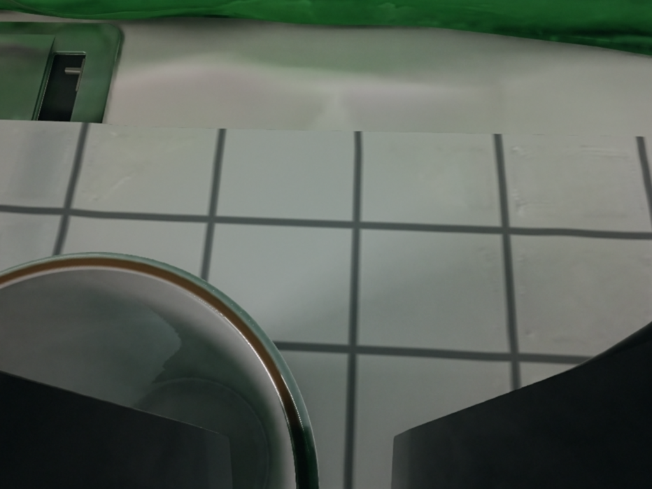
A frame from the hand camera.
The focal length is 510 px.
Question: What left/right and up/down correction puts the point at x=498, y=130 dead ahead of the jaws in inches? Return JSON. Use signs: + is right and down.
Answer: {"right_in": 2.4, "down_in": -1.7}

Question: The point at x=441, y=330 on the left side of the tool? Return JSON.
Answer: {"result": false}

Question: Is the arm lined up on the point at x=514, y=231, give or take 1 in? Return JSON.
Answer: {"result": false}

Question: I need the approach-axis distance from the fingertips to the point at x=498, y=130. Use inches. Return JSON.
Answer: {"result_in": 4.3}

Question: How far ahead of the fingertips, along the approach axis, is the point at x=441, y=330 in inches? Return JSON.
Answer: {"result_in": 2.7}

